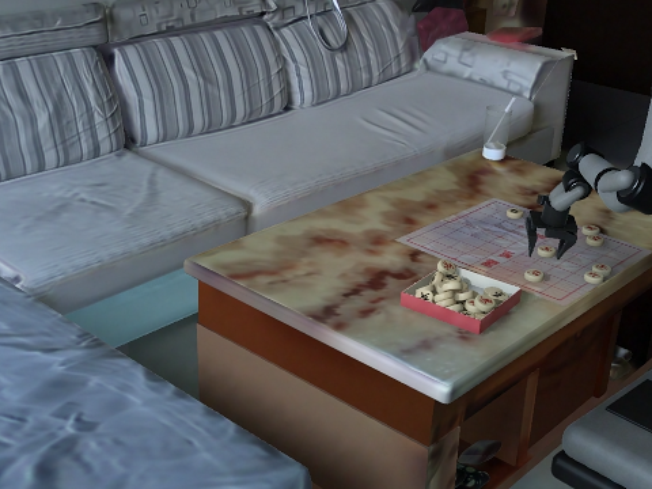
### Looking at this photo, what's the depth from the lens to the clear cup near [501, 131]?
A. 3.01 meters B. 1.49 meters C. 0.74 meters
A. 3.01 meters

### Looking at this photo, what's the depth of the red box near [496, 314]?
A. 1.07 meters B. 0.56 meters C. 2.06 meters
C. 2.06 meters

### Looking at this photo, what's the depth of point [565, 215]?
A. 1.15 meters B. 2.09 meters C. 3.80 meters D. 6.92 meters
B. 2.09 meters

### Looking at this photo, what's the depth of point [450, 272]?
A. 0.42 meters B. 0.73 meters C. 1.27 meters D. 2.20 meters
D. 2.20 meters

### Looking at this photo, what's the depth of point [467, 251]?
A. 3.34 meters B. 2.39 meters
B. 2.39 meters

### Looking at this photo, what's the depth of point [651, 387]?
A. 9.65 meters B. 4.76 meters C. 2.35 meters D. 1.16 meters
C. 2.35 meters

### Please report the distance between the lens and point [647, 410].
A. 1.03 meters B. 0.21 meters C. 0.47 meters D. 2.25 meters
D. 2.25 meters

